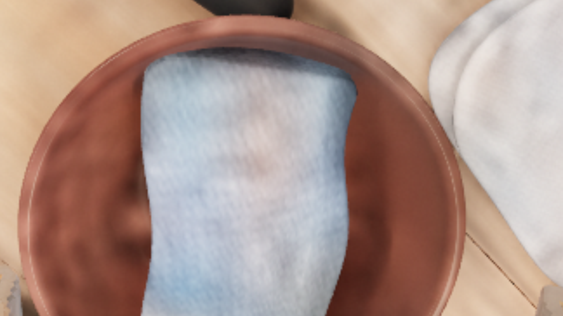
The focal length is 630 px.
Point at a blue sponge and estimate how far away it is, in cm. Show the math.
Pixel: (221, 256)
Opposite edges: (151, 210), (348, 222)
Size in the image = √((348 - 151)² + (222 - 210)²) = 197 px
Physical size ≈ 6.4 cm
Distance from the camera = focal length × physical size / size in the image = 630 × 6.4 / 197 = 20.5 cm
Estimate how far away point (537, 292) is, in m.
0.281
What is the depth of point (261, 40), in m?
0.187
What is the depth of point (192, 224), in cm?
20.5
